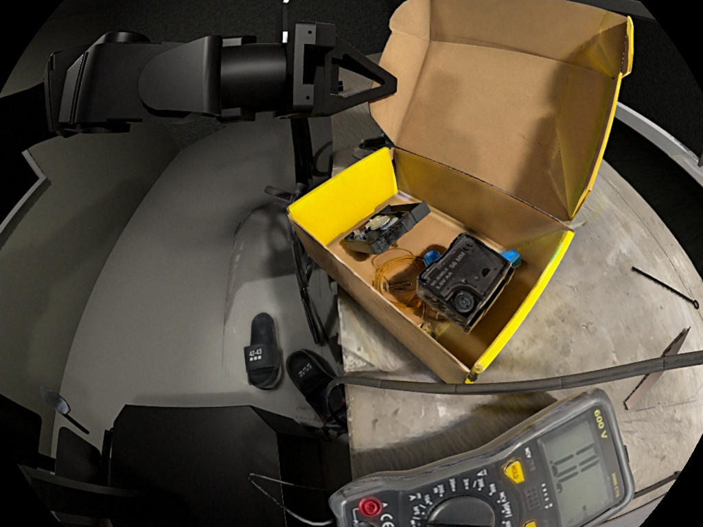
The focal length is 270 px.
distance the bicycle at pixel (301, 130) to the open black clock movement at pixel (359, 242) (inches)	20.6
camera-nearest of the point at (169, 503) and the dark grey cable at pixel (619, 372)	dark grey cable at pixel (619, 372)
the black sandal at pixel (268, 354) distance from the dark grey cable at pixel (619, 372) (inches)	31.9
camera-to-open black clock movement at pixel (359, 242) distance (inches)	8.1
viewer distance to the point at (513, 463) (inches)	3.2
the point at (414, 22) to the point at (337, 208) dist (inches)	7.7
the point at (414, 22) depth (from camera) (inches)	6.7
